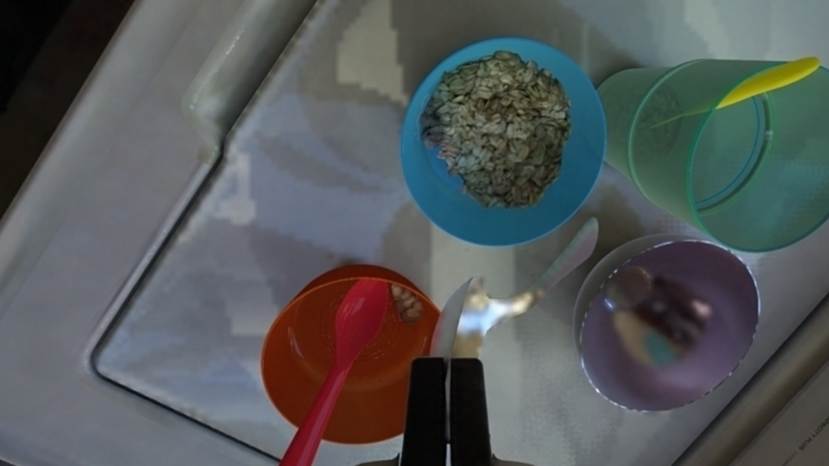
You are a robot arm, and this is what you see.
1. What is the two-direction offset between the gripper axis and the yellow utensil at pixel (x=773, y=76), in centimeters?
12.6 cm right, then 4.0 cm up
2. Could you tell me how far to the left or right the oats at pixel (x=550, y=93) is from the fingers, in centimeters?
6.3 cm right
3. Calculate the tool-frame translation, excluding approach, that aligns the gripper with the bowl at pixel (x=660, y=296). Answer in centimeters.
15.7 cm right, then 15.2 cm down
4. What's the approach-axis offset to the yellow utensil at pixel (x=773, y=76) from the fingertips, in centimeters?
12.8 cm
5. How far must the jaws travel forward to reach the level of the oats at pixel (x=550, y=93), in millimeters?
251 mm
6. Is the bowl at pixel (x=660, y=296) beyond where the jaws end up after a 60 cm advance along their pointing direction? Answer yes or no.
no
